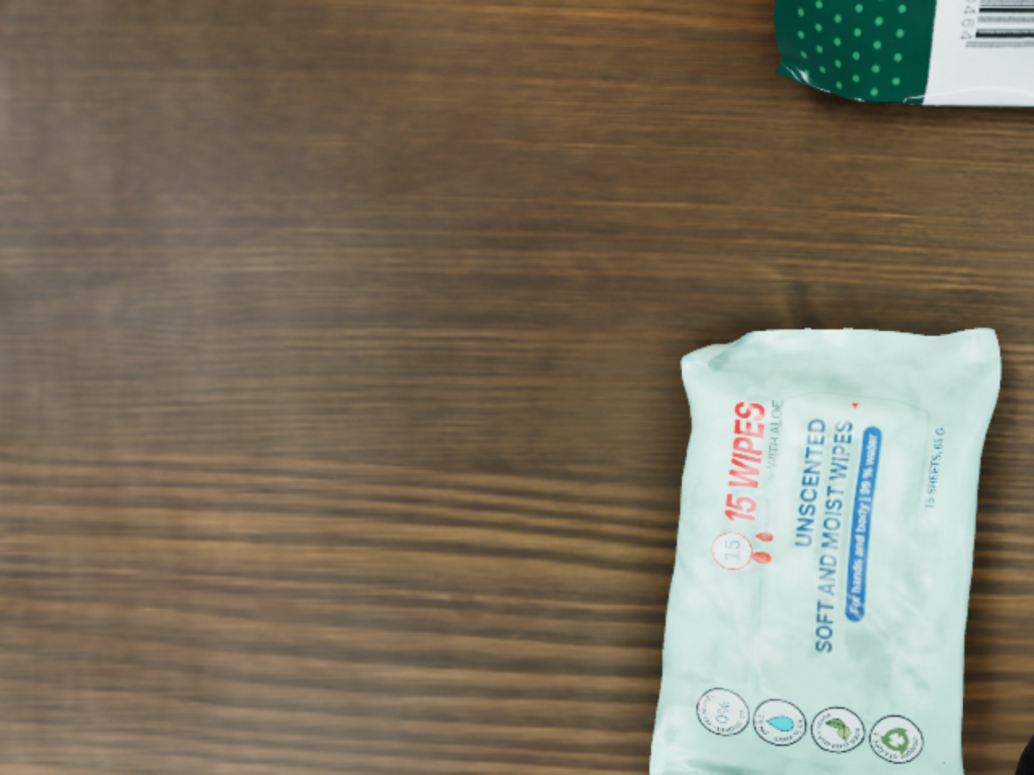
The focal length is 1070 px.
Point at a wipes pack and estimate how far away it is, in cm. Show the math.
Position in the image: (777, 609)
Endpoints: (677, 540), (972, 563)
Span in pixels = sqrt((972 - 677)**2 + (563 - 540)**2) = 296 px
Actual span ~ 7.2 cm
Distance = focal length * actual span / span in pixels = 1070 * 7.2 / 296 = 26.0 cm
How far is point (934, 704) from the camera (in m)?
0.270
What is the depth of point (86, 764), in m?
0.292
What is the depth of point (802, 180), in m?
0.286
